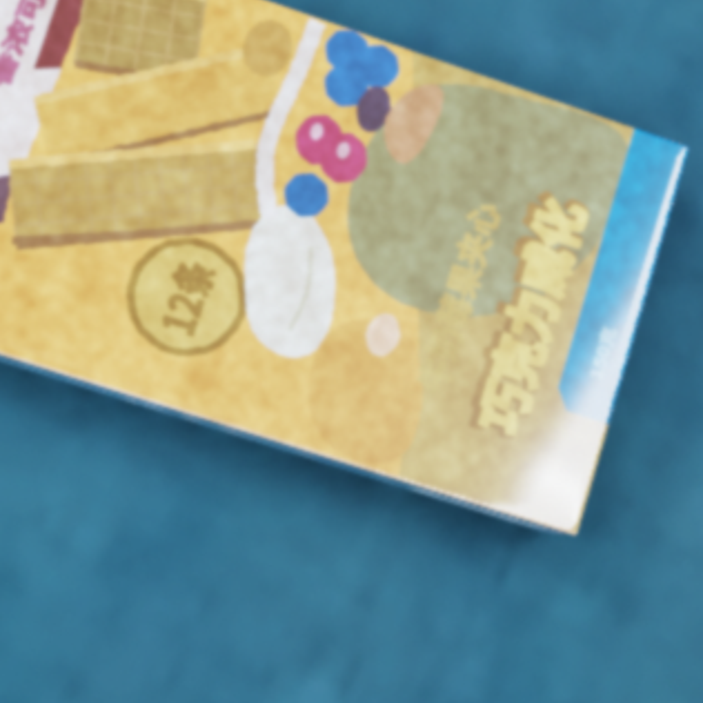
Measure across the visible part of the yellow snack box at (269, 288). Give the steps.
Actual span ≈ 8.9 cm
Opposite edges: (220, 431), (358, 31)
Apparent span = √((358 − 220)² + (431 − 31)²) = 423 px
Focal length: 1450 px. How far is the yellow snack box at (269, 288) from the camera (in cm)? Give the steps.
Distance from the camera = focal length × actual span ÷ apparent span = 1450 × 8.9 ÷ 423 = 30.5 cm
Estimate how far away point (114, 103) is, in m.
0.297
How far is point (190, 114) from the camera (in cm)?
29.9
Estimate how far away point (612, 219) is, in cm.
31.0
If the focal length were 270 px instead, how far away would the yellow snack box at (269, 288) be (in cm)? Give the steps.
Distance from the camera = focal length × actual span ÷ apparent span = 270 × 8.9 ÷ 423 = 5.7 cm
